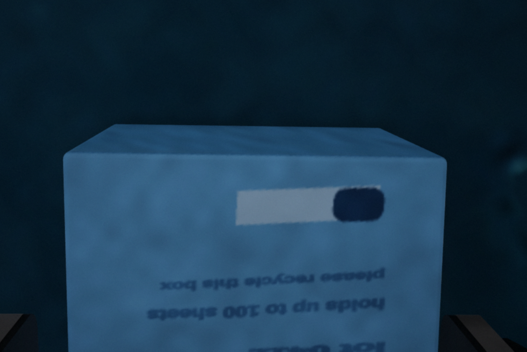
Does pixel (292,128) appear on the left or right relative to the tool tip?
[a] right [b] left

a

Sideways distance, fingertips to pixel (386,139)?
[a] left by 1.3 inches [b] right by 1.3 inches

b

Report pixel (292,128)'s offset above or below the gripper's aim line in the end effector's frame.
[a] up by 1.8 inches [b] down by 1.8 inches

a

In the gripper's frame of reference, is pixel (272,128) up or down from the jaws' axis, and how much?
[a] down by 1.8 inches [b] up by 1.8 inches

b

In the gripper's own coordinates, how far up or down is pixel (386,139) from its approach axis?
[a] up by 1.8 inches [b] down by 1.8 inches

a

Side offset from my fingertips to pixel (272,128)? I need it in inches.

Right by 0.3 inches.

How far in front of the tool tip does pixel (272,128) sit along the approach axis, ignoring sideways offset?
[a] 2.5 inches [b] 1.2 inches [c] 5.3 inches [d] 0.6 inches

b

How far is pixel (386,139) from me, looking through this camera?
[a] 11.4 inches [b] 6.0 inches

b

